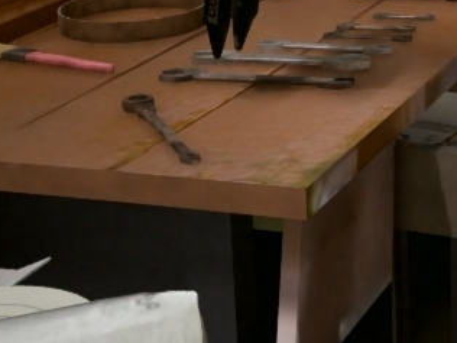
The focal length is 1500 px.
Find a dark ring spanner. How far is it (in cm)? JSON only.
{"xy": [141, 109], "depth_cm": 125.3}
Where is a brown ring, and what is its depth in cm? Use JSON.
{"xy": [148, 25], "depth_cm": 151.1}
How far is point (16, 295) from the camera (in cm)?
107.6
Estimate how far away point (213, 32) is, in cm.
127.3
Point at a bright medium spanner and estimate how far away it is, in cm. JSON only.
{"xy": [269, 45], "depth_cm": 145.5}
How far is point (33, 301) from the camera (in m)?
1.07
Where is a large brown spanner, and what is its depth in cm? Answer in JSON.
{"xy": [330, 83], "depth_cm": 131.1}
